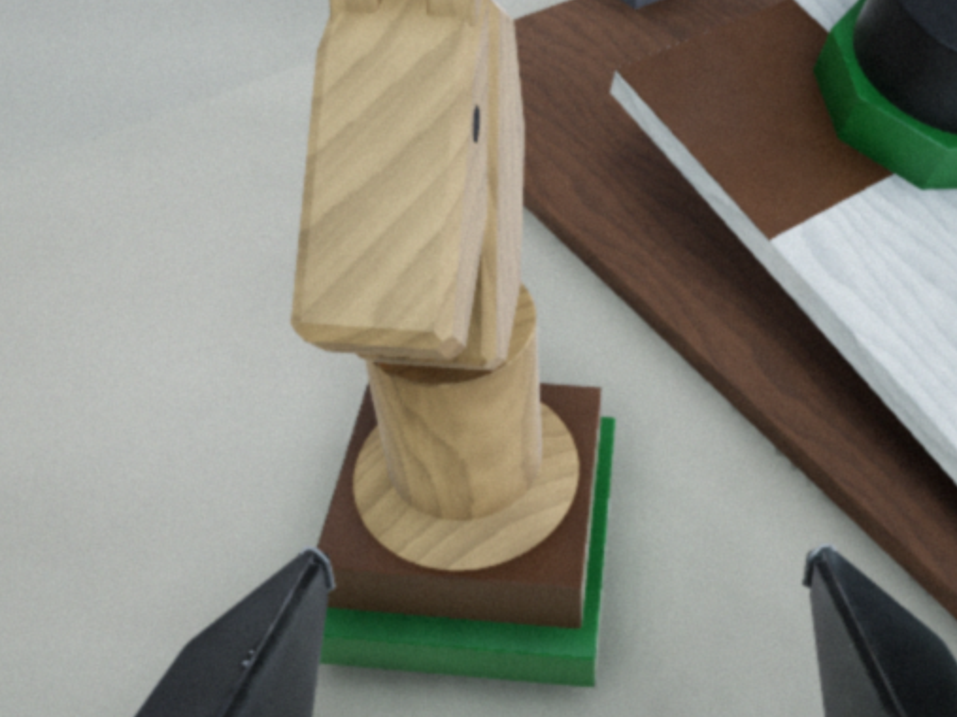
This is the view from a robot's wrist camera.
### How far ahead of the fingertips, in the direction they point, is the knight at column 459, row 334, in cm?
approx. 1.4 cm

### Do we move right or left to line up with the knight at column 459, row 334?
left

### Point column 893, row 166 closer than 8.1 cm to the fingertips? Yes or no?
no

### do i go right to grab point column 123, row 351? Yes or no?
no

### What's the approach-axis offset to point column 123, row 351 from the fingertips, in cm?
approx. 10.2 cm

